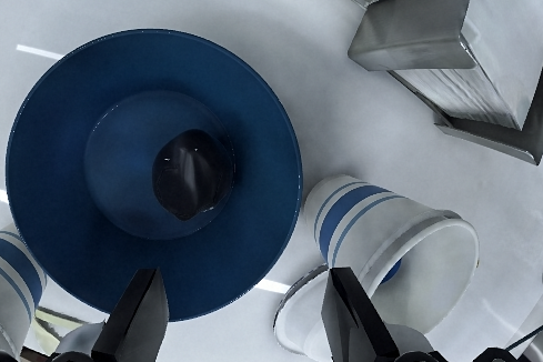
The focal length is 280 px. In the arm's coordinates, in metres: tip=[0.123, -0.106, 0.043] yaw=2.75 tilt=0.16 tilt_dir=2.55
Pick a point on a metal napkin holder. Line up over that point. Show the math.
Metal napkin holder: pixel (426, 26)
Spot straight below the gripper: (222, 190)
Offset right in the picture ≈ 0.106 m
Offset up in the picture ≈ 0.108 m
Picture right, in the arm's axes = (cos(yaw), sin(yaw)) = (cos(2.75), sin(2.75)) = (-0.924, 0.382)
Picture up, in the arm's axes = (-sin(yaw), cos(yaw)) = (-0.382, -0.924)
Move = offset right · picture right + offset up · picture up = 0.106 · (-0.924, 0.382) + 0.108 · (-0.382, -0.924) = (-0.139, -0.059) m
New position = tip + move = (0.123, -0.106) + (-0.139, -0.059) = (-0.016, -0.165) m
Length of the move = √((-0.139)² + (-0.059)²) = 0.151 m
Lined up already (within 0.02 m)? 0.151 ≥ 0.02, so no
